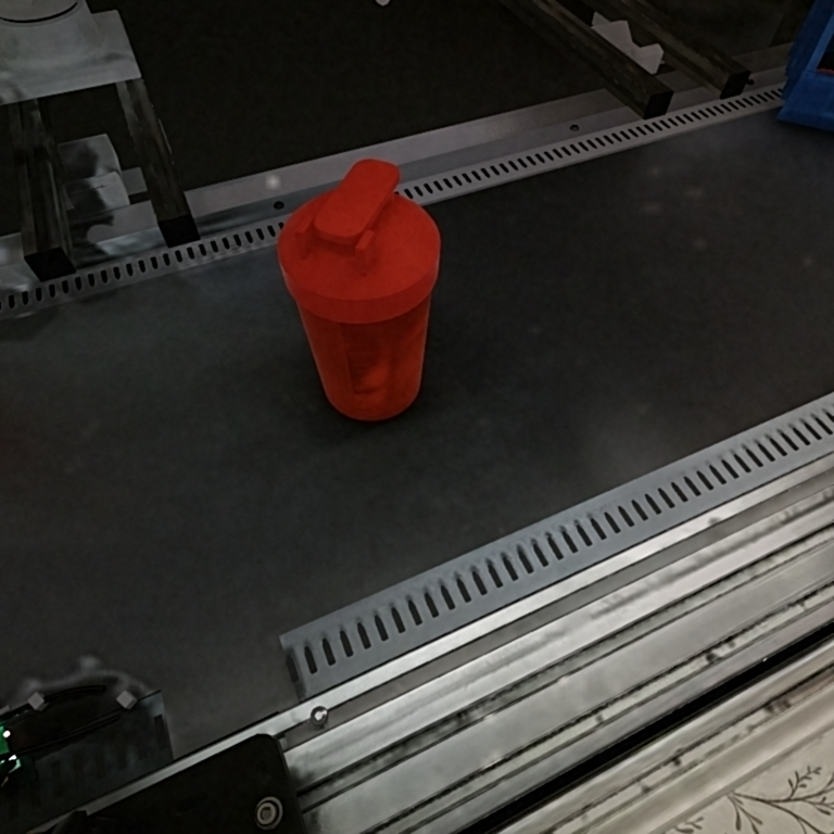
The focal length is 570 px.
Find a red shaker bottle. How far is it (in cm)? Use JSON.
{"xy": [352, 303], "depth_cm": 30.7}
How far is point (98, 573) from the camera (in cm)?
36.3
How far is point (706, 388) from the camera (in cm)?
44.7
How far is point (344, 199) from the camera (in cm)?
30.6
